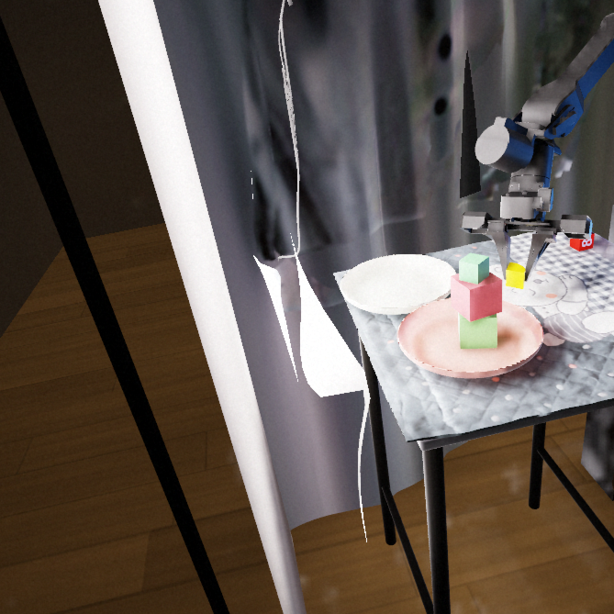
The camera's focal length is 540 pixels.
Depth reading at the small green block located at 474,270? 706 millimetres
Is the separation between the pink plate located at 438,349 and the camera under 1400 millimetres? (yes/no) yes
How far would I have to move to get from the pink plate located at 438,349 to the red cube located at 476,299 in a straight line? 97 millimetres
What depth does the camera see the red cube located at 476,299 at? 713 millimetres
